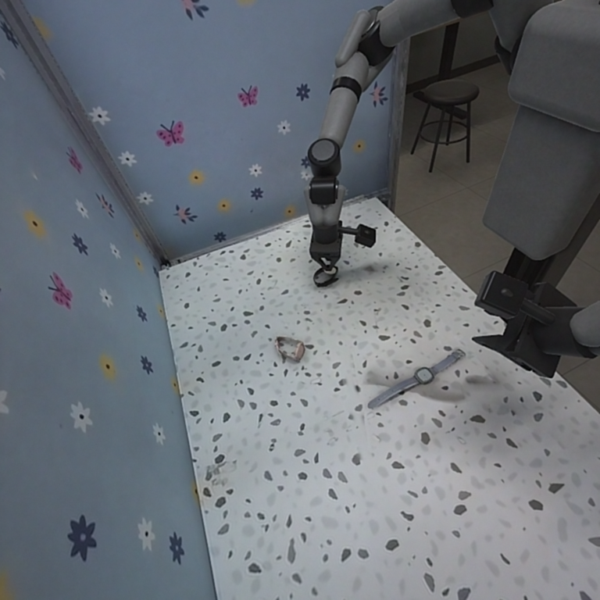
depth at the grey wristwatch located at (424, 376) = 667 mm
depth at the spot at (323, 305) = 822 mm
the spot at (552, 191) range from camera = 625 mm
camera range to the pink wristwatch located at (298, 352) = 717 mm
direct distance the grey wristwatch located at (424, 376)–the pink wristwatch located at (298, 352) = 253 mm
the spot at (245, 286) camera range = 897 mm
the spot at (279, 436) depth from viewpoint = 638 mm
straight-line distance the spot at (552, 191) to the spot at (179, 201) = 859 mm
